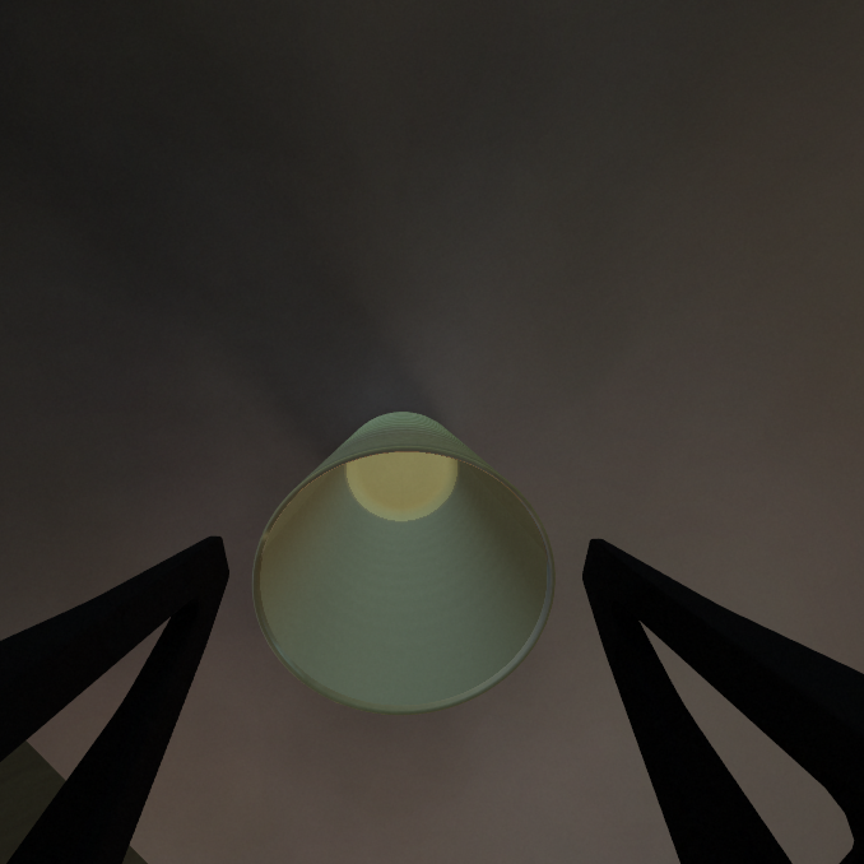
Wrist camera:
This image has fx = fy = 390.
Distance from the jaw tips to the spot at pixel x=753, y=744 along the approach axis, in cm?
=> 4.9cm.
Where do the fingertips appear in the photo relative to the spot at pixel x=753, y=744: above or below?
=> Above.
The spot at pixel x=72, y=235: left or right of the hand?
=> Left.
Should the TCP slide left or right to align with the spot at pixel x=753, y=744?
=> Right.
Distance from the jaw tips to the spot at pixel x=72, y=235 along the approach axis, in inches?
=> 3.4in.
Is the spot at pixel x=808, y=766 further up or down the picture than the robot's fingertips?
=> Down.
